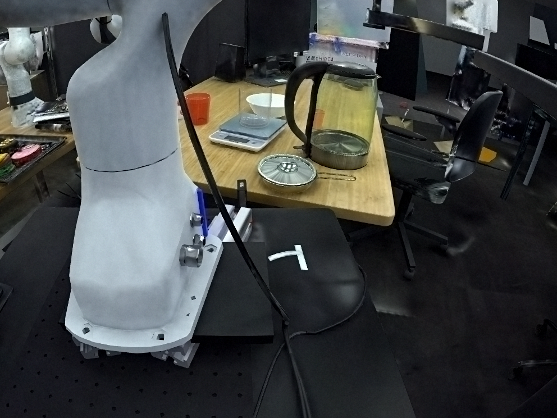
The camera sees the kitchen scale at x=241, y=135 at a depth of 82.7 centimetres.
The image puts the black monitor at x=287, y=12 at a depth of 123.8 centimetres.
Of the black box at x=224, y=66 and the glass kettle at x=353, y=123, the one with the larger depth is the black box.
